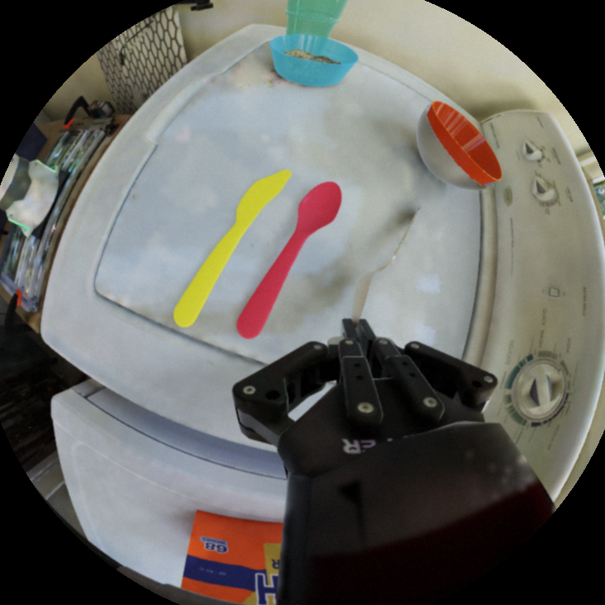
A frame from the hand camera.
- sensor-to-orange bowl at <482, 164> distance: 190 millimetres
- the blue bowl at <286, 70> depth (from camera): 173 millimetres
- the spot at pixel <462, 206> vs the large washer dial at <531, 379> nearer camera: the large washer dial at <531, 379>
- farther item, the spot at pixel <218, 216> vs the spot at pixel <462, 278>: the spot at pixel <462, 278>
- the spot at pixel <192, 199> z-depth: 176 millimetres
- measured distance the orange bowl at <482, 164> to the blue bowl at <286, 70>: 281 millimetres
